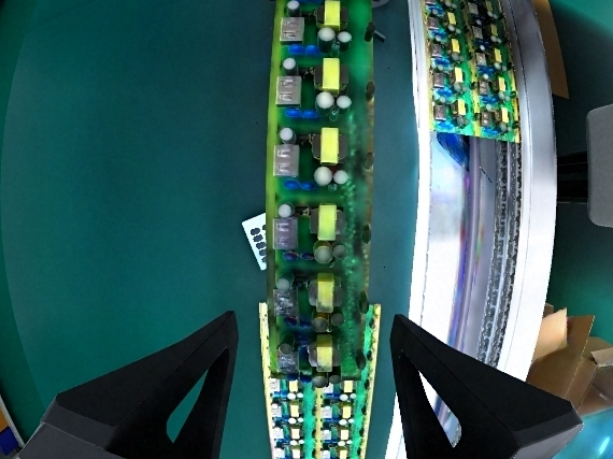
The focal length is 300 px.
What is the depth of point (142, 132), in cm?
22.3
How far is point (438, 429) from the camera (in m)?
0.081
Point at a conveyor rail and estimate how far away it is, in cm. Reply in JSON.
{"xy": [518, 344], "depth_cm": 26.0}
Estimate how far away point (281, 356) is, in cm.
13.3
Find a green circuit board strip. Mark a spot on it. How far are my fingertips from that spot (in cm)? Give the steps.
Where the fingertips would meet: pixel (314, 326), depth ≈ 11.3 cm
Green circuit board strip: pixel (316, 221), depth ≈ 12.1 cm
Ahead = object depth - fingertip depth = 12.1 - 11.3 = 0.8 cm
Right of the fingertips ≈ 0.1 cm
Down from the fingertips ≈ -4.0 cm
Straight-line distance = √(ahead² + right² + down²) = √(0.8² + 0.1² + (-4.0)²) = 4.1 cm
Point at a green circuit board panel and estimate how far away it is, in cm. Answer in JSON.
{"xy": [451, 27], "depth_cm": 21.9}
